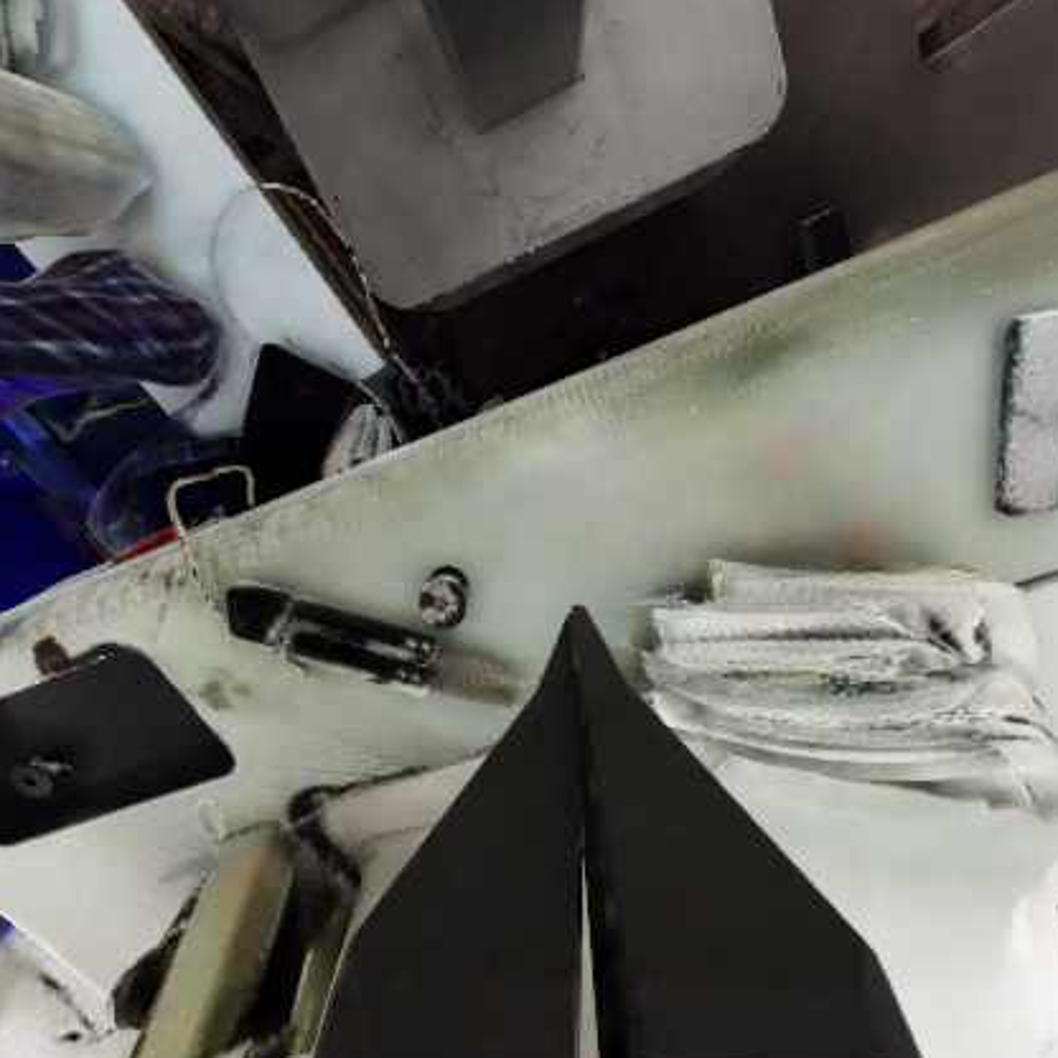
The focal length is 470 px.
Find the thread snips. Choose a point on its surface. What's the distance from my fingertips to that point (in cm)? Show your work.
Where the fingertips would meet: pixel (577, 634), depth ≈ 11.2 cm
Thread snips: pixel (451, 672), depth ≈ 16.5 cm
Forward = object depth − fingertip depth = 16.5 − 11.2 = 5.3 cm
Right of the fingertips ≈ -4.0 cm
Down from the fingertips ≈ 3.2 cm
Straight-line distance = √(forward² + right² + down²) = √(5.3² + (-4.0)² + 3.2²) = 7.4 cm
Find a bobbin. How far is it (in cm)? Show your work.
Pixel: (436, 609)
Edges: (445, 565), (445, 627)
Span in the image = 627 − 565 = 62 px
True span ≈ 2.0 cm
Distance = focal length × true span ÷ span in the image = 470 × 2.0 ÷ 62 = 15.2 cm
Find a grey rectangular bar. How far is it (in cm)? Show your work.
Pixel: (1023, 456)
Edges: (1029, 513), (1045, 313)
Span in the image = √((1045 − 1029)² + (513 − 313)²) = 201 px
True span ≈ 5.8 cm
Distance = focal length × true span ÷ span in the image = 470 × 5.8 ÷ 201 = 13.6 cm
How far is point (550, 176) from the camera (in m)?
0.513
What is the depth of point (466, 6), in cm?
30.7
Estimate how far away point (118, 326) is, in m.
0.292
